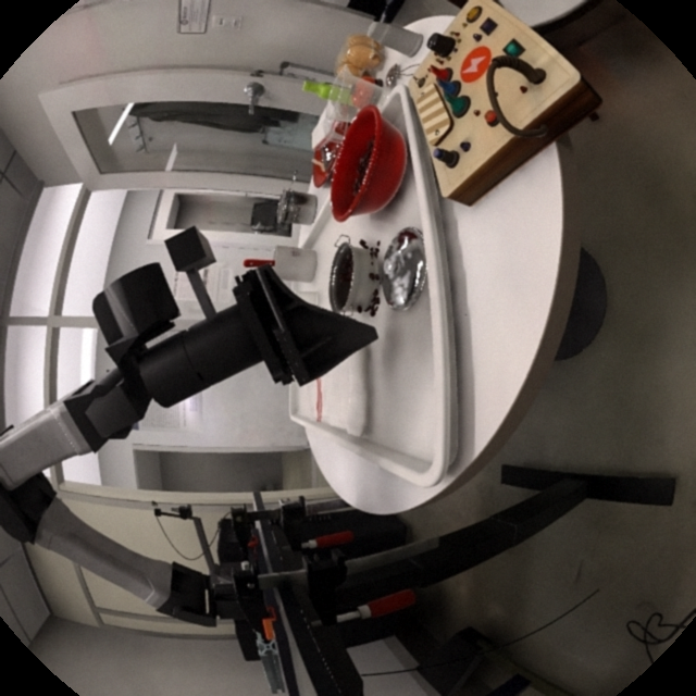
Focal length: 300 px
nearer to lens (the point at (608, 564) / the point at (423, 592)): point at (608, 564)
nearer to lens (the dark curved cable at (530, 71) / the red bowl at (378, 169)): dark curved cable
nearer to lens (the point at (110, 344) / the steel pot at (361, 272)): point at (110, 344)
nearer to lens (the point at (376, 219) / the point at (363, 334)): point at (363, 334)
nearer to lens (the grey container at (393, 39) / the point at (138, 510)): grey container at (393, 39)
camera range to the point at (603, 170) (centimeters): 57.1
